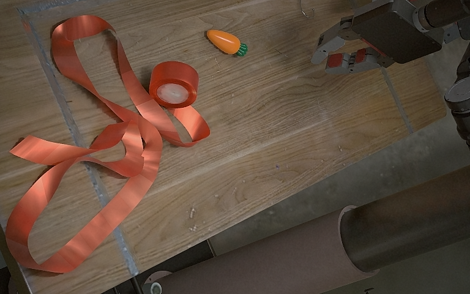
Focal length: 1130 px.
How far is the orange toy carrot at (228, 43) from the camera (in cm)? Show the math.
True size ≈ 9.0 cm
Endpoints: (206, 32), (245, 52)
Size in pixels = √((245 − 206)² + (52 − 32)²) = 44 px
Distance from the camera = focal length × true size ÷ size in pixels = 1130 × 9.0 ÷ 44 = 231.1 cm
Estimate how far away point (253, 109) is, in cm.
221.5
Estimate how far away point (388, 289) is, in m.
3.04
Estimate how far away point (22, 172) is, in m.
1.72
